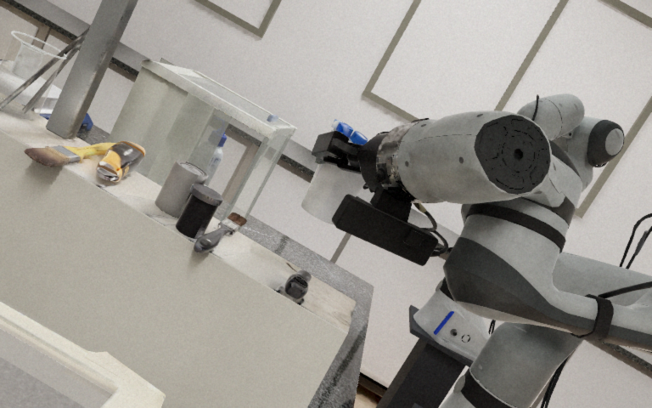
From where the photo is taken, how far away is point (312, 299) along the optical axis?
698 millimetres

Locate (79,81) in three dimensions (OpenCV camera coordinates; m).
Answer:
(-0.299, -0.149, 0.742)

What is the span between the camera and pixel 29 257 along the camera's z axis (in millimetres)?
691

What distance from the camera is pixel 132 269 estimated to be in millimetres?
679

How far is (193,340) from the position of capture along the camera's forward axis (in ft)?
2.232

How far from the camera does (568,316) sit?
1.898 ft

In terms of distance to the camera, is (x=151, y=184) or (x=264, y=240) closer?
(x=151, y=184)

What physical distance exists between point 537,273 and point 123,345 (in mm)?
453

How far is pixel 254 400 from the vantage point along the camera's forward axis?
0.681m

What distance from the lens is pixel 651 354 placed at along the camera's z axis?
33.76 inches

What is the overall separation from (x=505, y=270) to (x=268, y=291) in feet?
0.824

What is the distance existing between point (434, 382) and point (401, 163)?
1110 mm

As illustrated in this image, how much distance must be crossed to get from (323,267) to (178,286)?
1.026 metres

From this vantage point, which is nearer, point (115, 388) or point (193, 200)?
point (115, 388)

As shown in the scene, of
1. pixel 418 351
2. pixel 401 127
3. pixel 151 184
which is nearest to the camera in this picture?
pixel 401 127

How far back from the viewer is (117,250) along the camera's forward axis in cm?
67.9

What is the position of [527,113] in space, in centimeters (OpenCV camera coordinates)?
(49.5, -22.2, 150.2)
